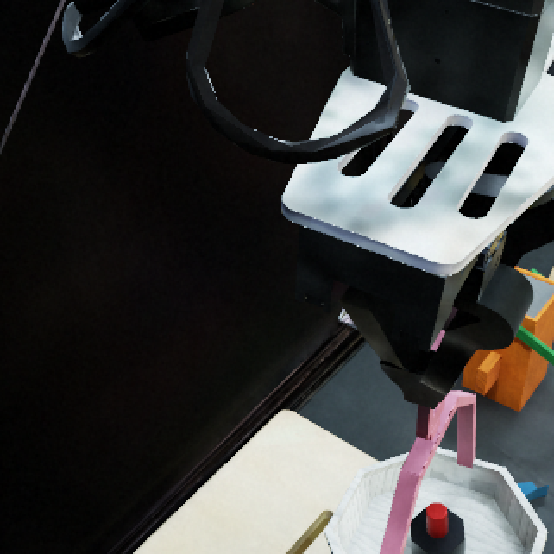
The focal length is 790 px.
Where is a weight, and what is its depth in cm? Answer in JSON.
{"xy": [447, 541], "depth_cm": 34.9}
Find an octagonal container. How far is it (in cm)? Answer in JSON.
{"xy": [384, 509], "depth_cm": 38.3}
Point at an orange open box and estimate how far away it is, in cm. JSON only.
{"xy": [485, 368], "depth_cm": 61.9}
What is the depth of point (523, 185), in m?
0.18
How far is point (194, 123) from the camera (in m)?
0.47
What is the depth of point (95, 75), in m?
0.39
